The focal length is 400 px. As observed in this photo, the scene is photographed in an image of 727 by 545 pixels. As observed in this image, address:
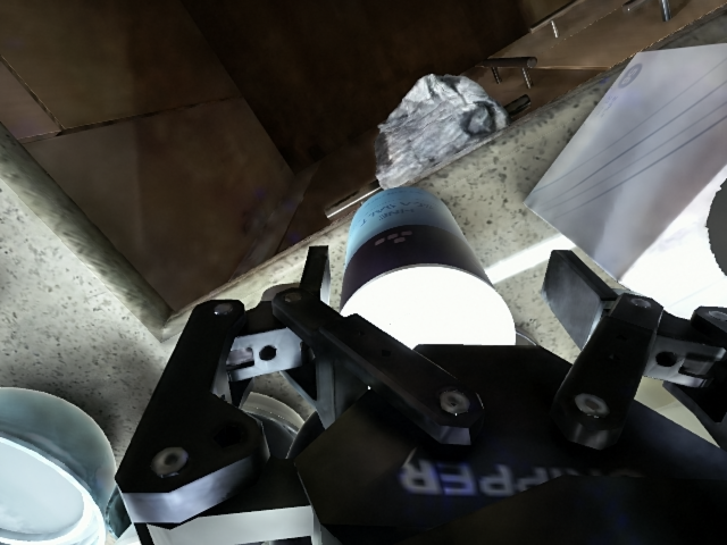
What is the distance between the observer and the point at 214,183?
0.616 m

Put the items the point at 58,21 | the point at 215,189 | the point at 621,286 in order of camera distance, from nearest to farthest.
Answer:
the point at 621,286
the point at 58,21
the point at 215,189

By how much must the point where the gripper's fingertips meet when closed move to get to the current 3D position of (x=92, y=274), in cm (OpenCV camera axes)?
(-25.0, 0.9, 15.7)

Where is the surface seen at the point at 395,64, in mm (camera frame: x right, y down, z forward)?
(82, -528, 1023)

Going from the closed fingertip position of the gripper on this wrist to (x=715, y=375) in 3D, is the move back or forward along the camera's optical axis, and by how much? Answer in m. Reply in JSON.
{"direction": "back", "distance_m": 0.058}

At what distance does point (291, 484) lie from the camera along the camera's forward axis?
0.241 ft

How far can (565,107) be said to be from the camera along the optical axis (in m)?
0.274

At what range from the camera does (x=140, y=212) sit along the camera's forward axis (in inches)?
16.96

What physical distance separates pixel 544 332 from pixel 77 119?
49.5 centimetres

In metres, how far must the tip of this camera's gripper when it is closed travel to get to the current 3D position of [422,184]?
0.140

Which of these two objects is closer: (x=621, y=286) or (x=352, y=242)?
(x=352, y=242)

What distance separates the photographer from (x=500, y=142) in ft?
0.934

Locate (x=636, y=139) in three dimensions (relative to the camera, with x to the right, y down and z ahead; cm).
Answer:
(14.6, -7.1, 21.6)

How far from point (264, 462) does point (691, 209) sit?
190 mm

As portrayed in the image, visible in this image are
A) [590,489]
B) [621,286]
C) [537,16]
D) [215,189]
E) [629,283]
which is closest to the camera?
[590,489]

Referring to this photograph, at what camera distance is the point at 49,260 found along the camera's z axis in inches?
12.76

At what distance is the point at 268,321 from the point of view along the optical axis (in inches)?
4.49

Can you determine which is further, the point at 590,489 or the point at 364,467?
the point at 364,467

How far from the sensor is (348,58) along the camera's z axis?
3.342 ft

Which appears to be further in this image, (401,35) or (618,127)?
(401,35)

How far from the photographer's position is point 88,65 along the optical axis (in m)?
0.467

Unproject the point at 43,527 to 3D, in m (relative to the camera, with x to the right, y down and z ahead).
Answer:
(-0.305, 0.243, 0.386)

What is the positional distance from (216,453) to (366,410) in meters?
0.030

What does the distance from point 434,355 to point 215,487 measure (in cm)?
5.4

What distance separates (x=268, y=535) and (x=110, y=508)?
0.323 m

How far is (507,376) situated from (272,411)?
0.295 meters

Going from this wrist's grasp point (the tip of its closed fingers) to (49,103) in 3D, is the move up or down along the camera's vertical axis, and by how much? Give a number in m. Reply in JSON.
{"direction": "up", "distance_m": 0.153}
